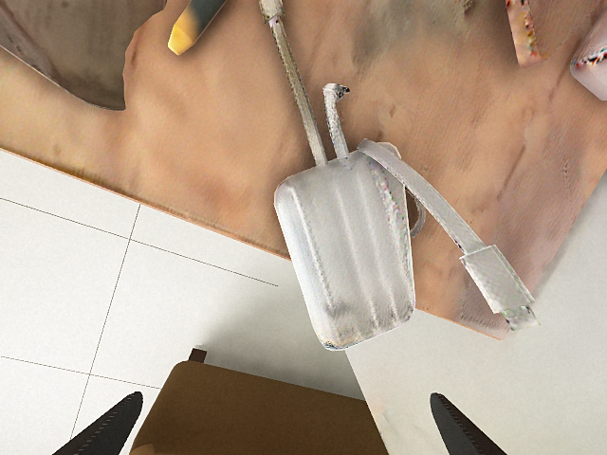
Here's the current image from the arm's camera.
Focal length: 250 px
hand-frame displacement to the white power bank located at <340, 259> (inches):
1 right, then 1 up, then 2 forward
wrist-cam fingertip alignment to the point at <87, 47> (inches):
3 left, then 5 up
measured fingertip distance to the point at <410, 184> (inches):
3
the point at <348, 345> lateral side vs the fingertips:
right
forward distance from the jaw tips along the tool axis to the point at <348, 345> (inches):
2
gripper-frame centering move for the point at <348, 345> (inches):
1 right, then 1 down
